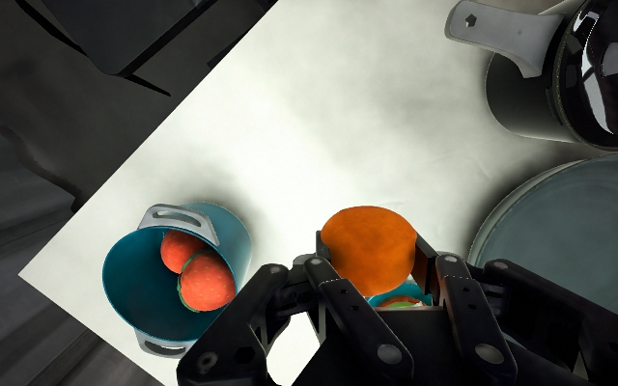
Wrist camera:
**Question:** which is deeper the orange fruit at (370,234) or the spot at pixel (504,361)
Answer in a sentence.
**Answer:** The orange fruit at (370,234) is farther.

**Question:** Need depth of the black pot at (527,81) from the camera. Answer in centimetres. Tell me briefly.
**Answer:** Estimated at 19.9 centimetres.

**Question:** What distance separates the spot at pixel (295,212) from the camera? Answer in centimetres. Answer in a sentence.
**Answer:** I'd estimate 29.2 centimetres.

